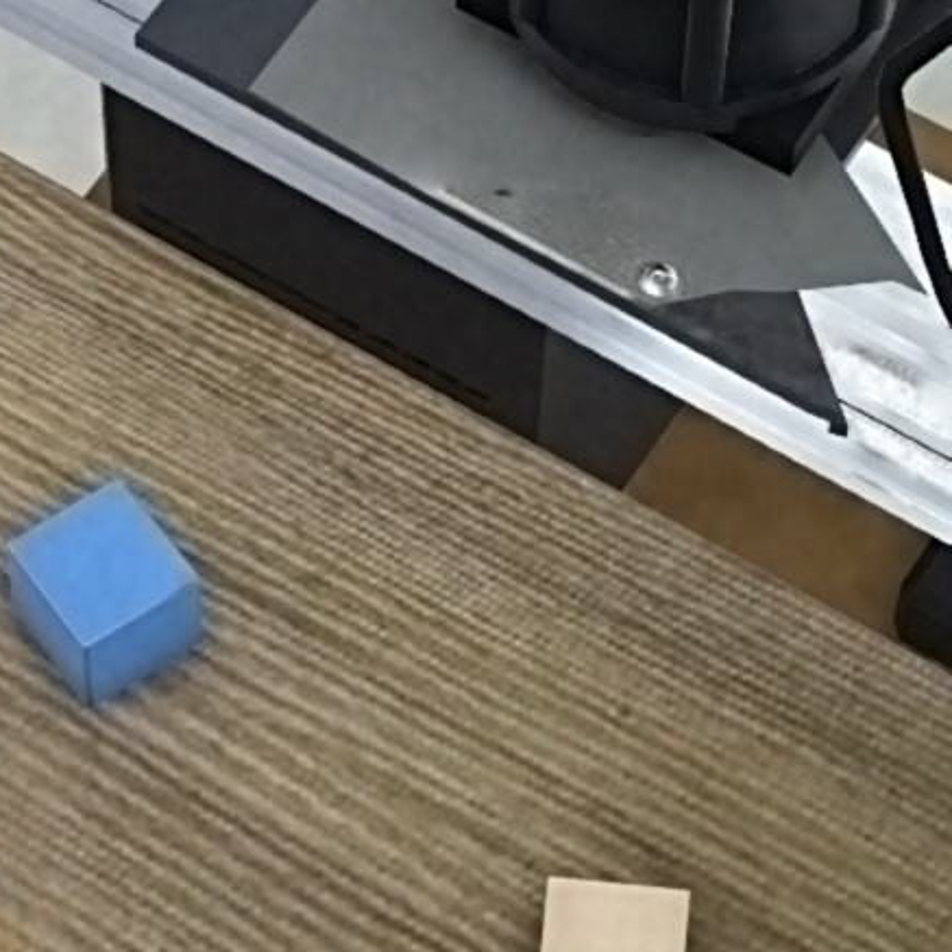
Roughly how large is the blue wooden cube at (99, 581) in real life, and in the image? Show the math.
True size ≈ 4.0 cm
Edges: (58, 512), (153, 670)
Size in the image = √((153 − 58)² + (670 − 512)²) = 184 px
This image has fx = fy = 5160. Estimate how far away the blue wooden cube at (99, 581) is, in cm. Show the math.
Depth = focal length × true size ÷ size in the image = 5160 × 4.0 ÷ 184 = 112.2 cm
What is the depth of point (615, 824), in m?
1.071
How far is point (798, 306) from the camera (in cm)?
112.1
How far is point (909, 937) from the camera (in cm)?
105.6
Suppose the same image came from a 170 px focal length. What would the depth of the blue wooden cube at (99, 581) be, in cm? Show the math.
Depth = focal length × true size ÷ size in the image = 170 × 4.0 ÷ 184 = 3.7 cm
